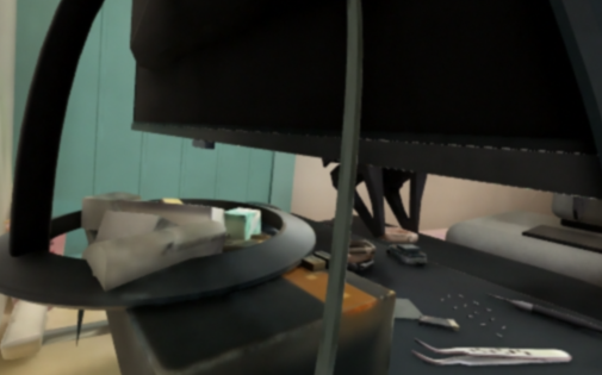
[request] From the camera's point of view, which is nearer: the teal small cube near 240,219 or the flat grey rectangular plate near 405,310?
[reply] teal small cube
[request] Of the spot at pixel 125,111 and the folded grey material near 119,254, which has the smaller depth?
[reply] folded grey material near 119,254
[request] how far away is the curved metal tweezers near 513,358 from the camera in this shot
(in cm) Digits only.
[reply] 23.8
[request] Work out whether the spot at pixel 521,52 or the spot at pixel 57,268 is the more distant one.
[reply] spot at pixel 57,268
[request] Can you measure the folded grey material near 119,254 to the teal small cube near 240,219 in cm? Digits only.
[reply] 10.5
